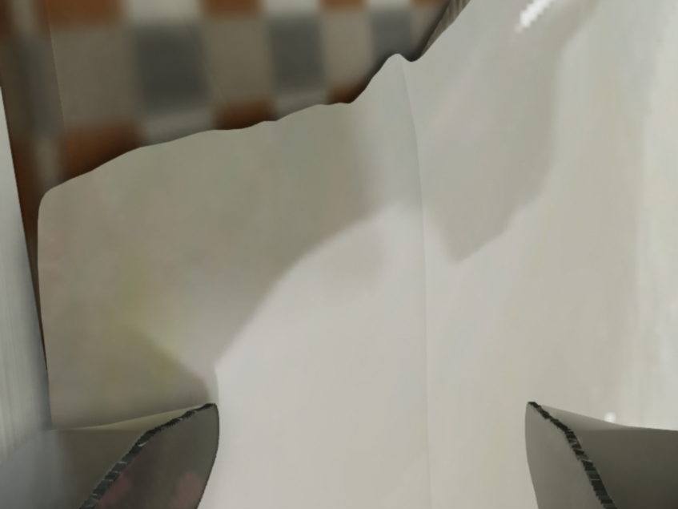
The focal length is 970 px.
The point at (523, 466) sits 11.6 cm from the gripper's fingertips.
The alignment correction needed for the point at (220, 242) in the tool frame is 2.4 cm to the left and 2.6 cm up.
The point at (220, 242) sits 3.7 cm from the gripper's fingertips.
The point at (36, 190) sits 6.2 cm from the gripper's fingertips.
